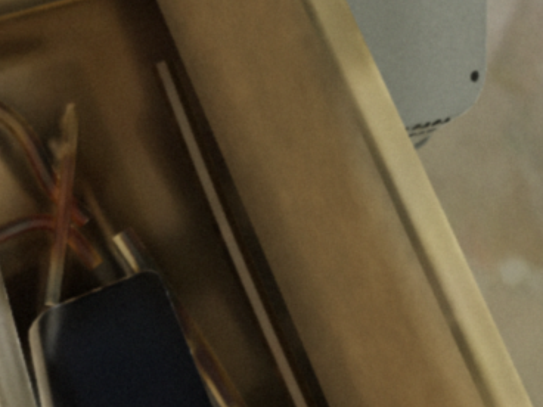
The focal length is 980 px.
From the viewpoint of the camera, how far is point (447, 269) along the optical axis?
0.20 meters

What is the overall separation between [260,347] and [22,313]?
0.06 metres

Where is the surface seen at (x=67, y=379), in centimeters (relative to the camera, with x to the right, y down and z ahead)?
(-4.7, 4.1, 22.6)

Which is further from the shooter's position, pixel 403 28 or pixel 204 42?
pixel 403 28

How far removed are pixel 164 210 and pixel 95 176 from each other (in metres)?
0.02

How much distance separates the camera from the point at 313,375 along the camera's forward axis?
0.886ft

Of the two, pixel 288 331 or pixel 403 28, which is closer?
pixel 288 331

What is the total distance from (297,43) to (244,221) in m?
0.07

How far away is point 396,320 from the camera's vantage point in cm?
21.6

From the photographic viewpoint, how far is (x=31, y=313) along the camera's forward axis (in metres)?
0.25

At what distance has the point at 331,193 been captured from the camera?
223mm

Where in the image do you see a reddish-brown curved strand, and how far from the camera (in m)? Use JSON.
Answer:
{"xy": [31, 152], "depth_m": 0.255}

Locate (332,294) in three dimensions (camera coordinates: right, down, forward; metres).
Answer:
(0.015, 0.022, 0.241)

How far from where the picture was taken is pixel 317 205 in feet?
0.76

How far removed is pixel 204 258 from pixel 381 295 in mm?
66

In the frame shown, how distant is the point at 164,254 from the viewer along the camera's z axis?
0.26 meters

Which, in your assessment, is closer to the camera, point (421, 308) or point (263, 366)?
point (421, 308)

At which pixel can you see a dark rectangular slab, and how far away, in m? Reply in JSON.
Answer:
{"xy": [92, 363], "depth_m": 0.229}

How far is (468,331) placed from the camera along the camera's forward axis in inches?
7.78
